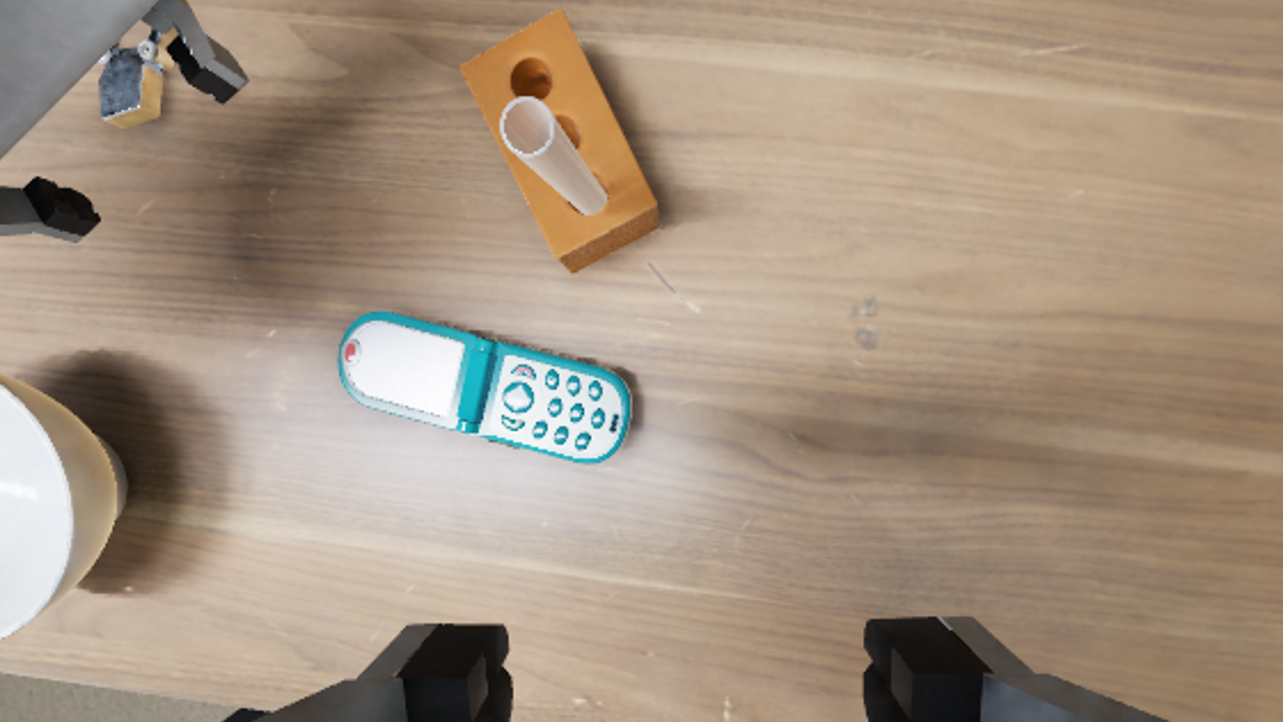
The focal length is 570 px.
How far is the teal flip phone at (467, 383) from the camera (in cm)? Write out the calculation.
Physical size ~ 15.9 cm
Edges: (339, 350), (629, 426)
Size in the image = sqrt((629 - 339)**2 + (426 - 350)**2) = 300 px
Distance from the camera = focal length * physical size / size in the image = 570 * 15.9 / 300 = 30.2 cm
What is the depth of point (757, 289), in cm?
30.3
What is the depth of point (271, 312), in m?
0.317
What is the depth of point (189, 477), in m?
0.328
